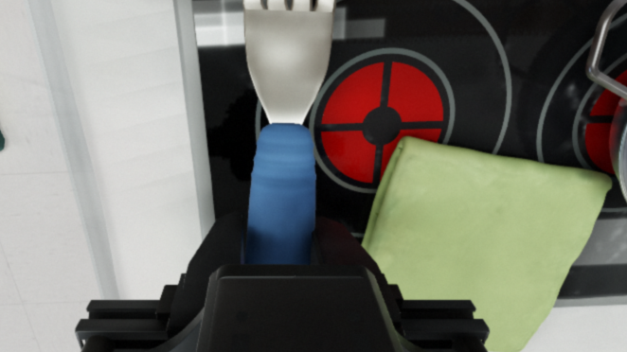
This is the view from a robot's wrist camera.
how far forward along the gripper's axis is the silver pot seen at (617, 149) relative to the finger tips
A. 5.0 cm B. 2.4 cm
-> B.
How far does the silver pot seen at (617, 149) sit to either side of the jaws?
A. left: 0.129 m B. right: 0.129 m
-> B.
